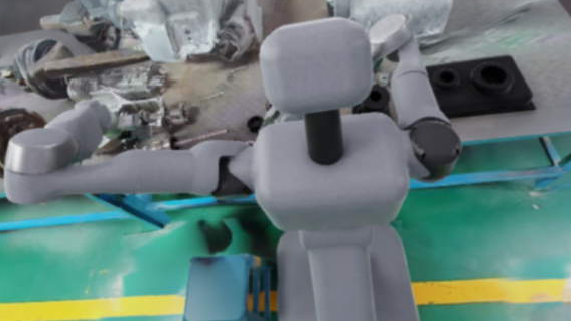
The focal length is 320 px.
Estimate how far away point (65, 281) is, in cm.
179.3
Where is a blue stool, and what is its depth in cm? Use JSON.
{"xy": [221, 284], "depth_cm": 124.4}
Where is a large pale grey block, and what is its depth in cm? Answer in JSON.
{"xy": [185, 16], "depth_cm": 119.8}
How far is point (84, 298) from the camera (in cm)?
172.9
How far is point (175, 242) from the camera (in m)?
1.819
